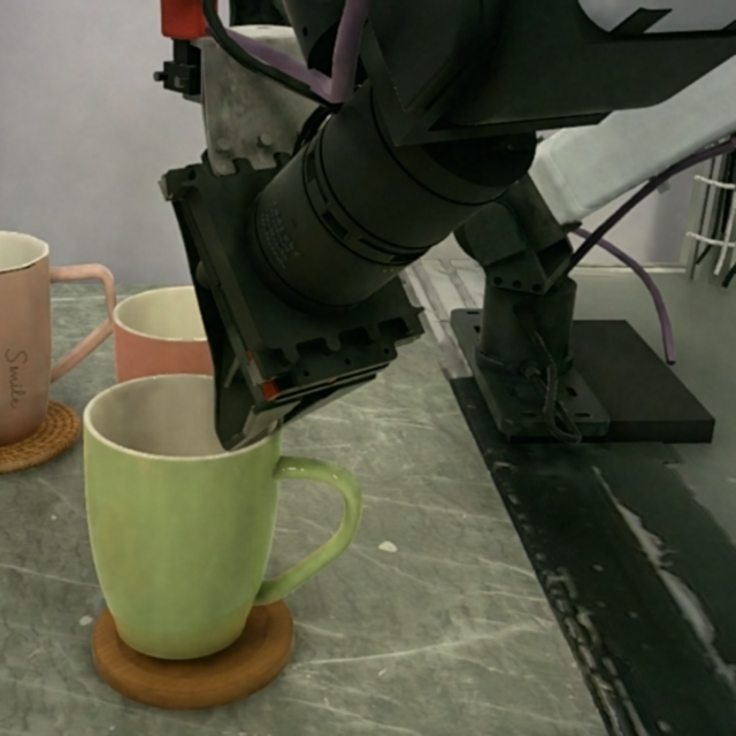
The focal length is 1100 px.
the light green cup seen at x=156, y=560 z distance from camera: 17.3 in.
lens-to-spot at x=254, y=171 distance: 16.9 in.
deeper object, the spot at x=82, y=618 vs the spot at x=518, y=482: The spot at x=518, y=482.
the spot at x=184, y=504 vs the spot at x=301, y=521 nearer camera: The spot at x=184, y=504.
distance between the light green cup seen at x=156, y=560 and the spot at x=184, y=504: 1.1 in.
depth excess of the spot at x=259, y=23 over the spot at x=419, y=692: 8.6 in.
